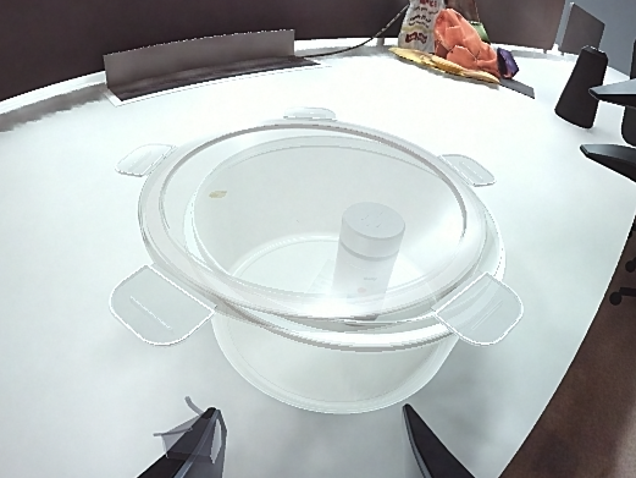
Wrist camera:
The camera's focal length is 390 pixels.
Input: From this vantage point, how far off is point (90, 319)? [inches]
Output: 8.1 in
Input: I want to know how far the dark flask located at (586, 65) is from the purple packet located at (507, 73). [inches]
Output: 10.0 in
Input: What's the distance to point (523, 205) from the camera position? [inches]
Output: 14.0 in
Input: camera to the purple packet located at (507, 73) distance pls
[inches]
Output: 32.2 in
Input: Now find how far the red orange cloth located at (447, 31) is from point (339, 26). [inches]
Output: 10.0 in
Input: the depth at the dark flask located at (586, 65)? [inches]
Output: 22.8 in
